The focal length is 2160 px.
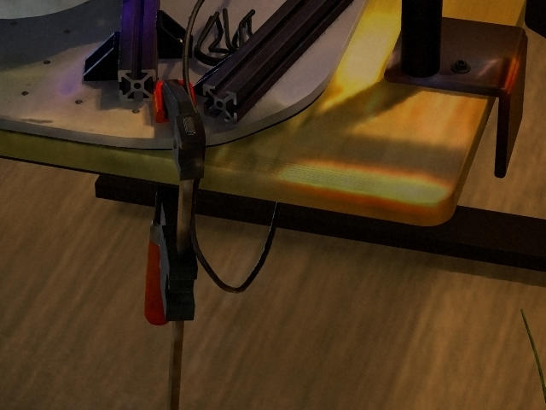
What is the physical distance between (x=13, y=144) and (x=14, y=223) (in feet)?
4.50

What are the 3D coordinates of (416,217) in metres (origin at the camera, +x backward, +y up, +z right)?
(-1.400, -0.008, 0.093)

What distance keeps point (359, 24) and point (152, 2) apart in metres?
0.15

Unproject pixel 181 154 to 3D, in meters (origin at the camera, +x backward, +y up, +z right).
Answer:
(-1.383, 0.032, -0.059)

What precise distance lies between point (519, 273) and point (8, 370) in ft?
2.14

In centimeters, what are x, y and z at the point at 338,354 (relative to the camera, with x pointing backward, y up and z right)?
(-260.5, -18.0, 7.9)

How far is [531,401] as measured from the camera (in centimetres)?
253.6

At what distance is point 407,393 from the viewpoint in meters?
2.55

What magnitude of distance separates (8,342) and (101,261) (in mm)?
189

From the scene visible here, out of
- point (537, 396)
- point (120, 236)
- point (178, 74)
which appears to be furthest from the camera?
point (120, 236)

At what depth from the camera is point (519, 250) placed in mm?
2686

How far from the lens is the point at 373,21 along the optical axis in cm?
156.0

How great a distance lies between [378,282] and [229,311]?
0.20m

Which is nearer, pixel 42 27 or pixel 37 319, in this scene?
pixel 42 27

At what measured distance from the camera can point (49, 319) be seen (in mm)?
2661

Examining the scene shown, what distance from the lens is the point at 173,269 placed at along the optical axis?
4.678ft

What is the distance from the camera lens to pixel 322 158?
1429mm

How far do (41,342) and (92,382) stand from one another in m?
0.10

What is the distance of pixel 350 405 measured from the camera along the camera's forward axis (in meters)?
2.53

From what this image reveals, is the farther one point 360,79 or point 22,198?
point 22,198

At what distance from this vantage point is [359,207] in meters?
1.41

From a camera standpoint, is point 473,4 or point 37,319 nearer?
point 473,4

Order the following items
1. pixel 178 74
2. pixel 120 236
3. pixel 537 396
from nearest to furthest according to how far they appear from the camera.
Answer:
pixel 178 74, pixel 537 396, pixel 120 236
